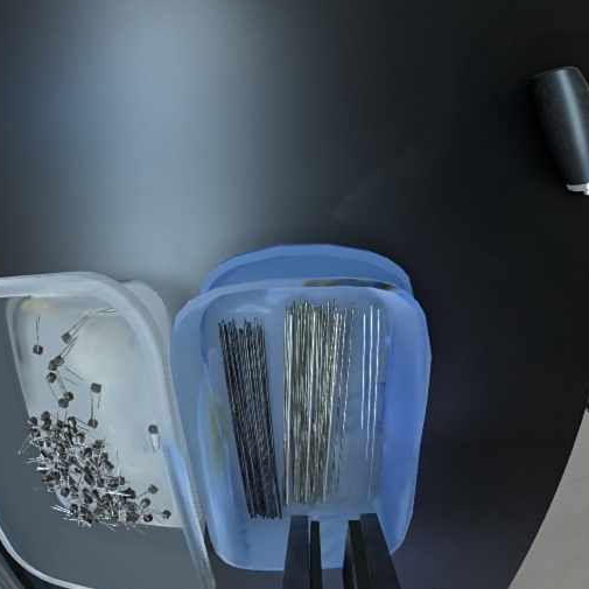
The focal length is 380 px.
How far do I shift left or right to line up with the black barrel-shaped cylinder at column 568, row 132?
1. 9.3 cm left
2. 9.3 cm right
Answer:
2.
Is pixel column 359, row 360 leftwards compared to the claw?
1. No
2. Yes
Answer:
1.
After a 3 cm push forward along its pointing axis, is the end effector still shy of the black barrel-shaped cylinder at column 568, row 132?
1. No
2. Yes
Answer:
2.
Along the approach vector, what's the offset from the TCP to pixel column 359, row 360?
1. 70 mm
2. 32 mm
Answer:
1.
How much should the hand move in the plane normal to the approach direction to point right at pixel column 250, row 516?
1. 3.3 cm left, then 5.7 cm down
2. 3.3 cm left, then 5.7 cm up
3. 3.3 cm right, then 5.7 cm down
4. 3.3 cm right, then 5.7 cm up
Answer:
1.
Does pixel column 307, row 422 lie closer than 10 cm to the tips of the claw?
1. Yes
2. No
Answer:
1.
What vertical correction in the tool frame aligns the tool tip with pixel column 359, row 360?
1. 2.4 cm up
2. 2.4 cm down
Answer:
1.
